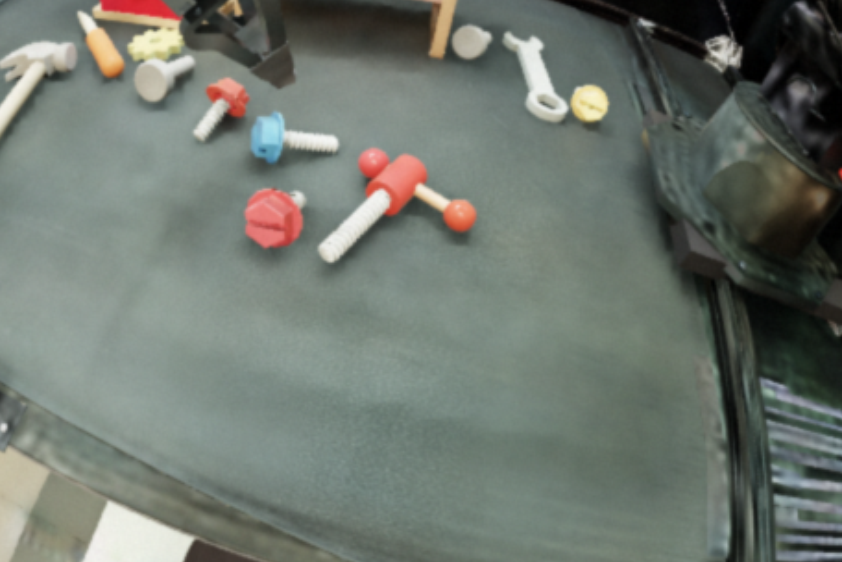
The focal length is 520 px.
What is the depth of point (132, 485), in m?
0.200
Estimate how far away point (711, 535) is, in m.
0.213
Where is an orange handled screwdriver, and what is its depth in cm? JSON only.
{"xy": [104, 60], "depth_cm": 37.1}
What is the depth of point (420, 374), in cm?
25.8
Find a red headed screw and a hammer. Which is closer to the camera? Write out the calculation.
Red headed screw: pixel (276, 217), depth ≈ 27.2 cm
Hammer: pixel (34, 61), depth ≈ 36.0 cm
Depths: 27.2 < 36.0
Closer: red headed screw
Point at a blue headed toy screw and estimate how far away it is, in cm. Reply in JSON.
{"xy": [272, 141], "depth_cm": 31.8}
